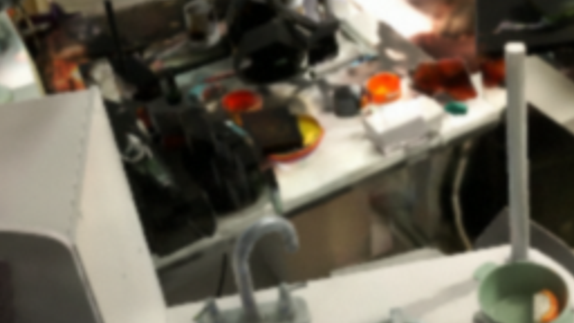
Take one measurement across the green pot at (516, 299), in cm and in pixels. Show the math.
True span ≈ 11.8 cm
Edge pixels: (480, 308), (569, 294)
Apparent span = √((569 − 480)² + (308 − 294)²) = 90 px
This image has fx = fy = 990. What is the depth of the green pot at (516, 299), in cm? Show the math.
Distance = focal length × true span / apparent span = 990 × 11.8 / 90 = 129.8 cm
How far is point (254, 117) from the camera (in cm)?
211.5
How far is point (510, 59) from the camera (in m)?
1.224
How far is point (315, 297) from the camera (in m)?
1.403
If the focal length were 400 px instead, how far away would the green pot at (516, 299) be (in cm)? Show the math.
Distance = focal length × true span / apparent span = 400 × 11.8 / 90 = 52.4 cm
